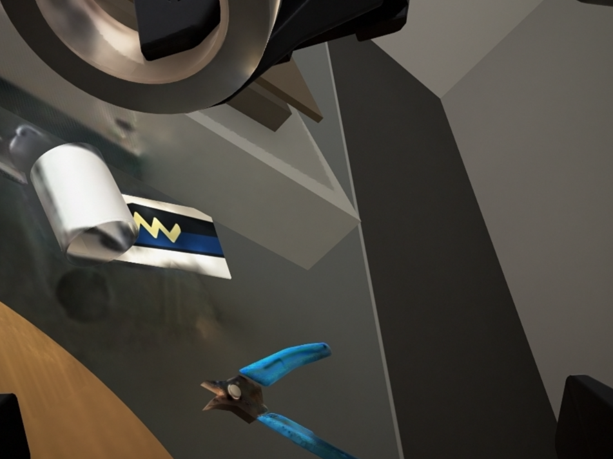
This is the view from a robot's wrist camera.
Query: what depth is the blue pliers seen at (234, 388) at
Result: About 385 millimeters.
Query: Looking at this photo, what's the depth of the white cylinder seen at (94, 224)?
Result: About 355 millimeters.
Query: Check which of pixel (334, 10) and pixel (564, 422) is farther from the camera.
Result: Pixel (334, 10).
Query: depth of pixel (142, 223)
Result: About 435 millimeters.
